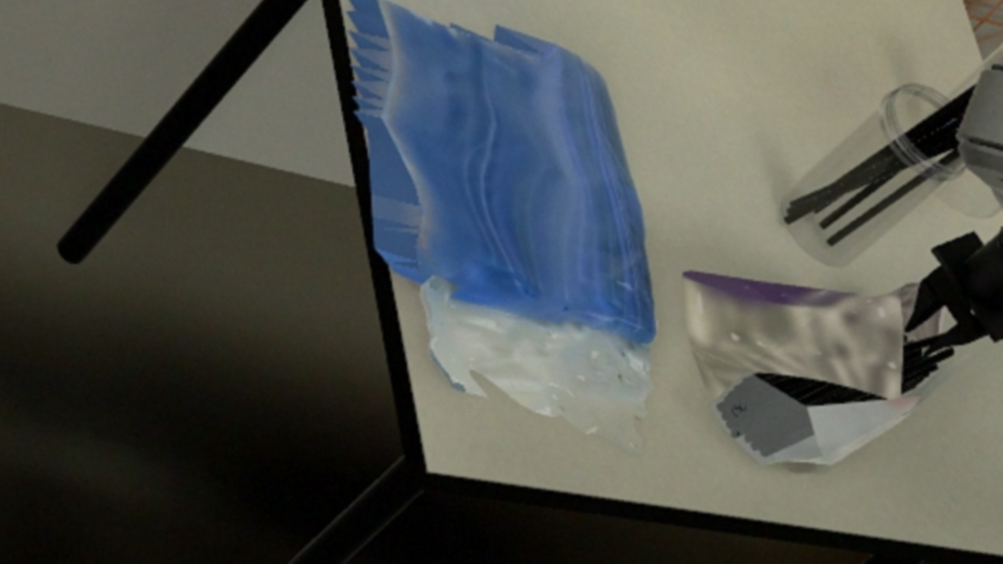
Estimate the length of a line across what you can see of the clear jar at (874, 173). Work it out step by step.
Actual size ≈ 9.5 cm
Opposite edges: (842, 139), (911, 212)
Size in pixels = √((911 - 842)² + (212 - 139)²) = 100 px
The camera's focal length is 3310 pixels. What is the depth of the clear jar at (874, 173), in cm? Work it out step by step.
Depth = focal length · actual size / size in pixels = 3310 · 9.5 / 100 = 314.4 cm
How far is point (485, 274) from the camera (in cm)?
287.8
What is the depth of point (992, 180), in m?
2.529
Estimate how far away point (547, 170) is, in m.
2.978
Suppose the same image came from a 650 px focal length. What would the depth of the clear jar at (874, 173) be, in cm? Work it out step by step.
Depth = focal length · actual size / size in pixels = 650 · 9.5 / 100 = 61.8 cm
